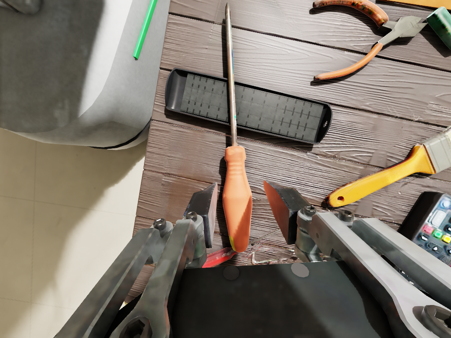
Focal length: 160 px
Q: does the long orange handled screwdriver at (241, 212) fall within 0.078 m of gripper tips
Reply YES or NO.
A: YES
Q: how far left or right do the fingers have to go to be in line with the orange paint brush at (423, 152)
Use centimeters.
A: 19.2 cm right
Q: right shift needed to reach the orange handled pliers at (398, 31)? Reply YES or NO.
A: YES
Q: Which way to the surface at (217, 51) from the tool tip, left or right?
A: Left
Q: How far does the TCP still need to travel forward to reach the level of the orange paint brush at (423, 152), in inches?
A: 1.5 in
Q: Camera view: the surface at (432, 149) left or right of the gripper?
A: Right
